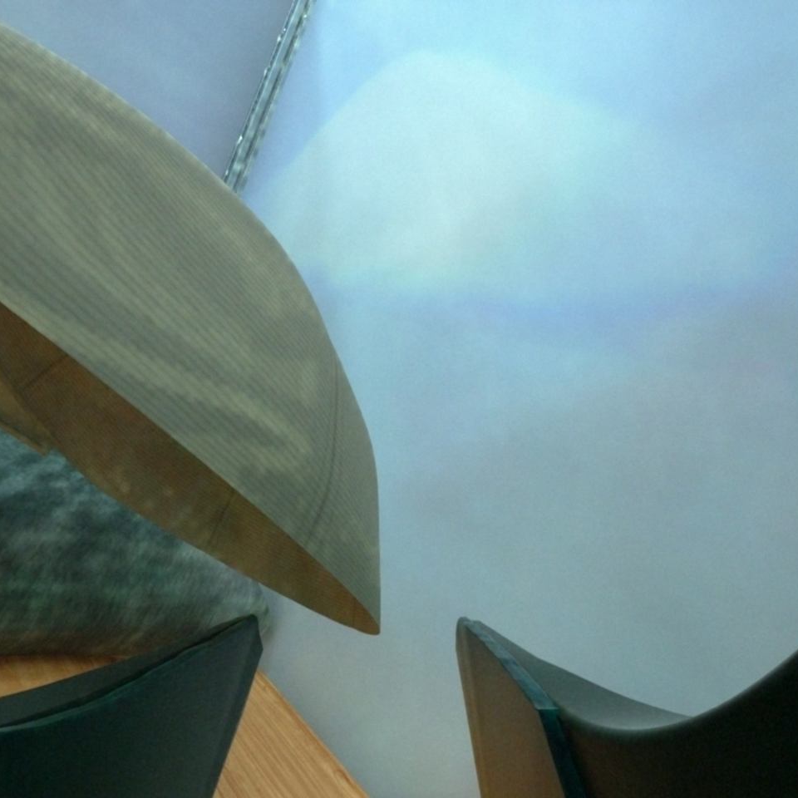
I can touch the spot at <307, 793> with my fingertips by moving five centimetres left, twenty-eight centimetres down and eight centimetres forward.
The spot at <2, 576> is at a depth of thirty centimetres.
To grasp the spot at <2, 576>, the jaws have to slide left.
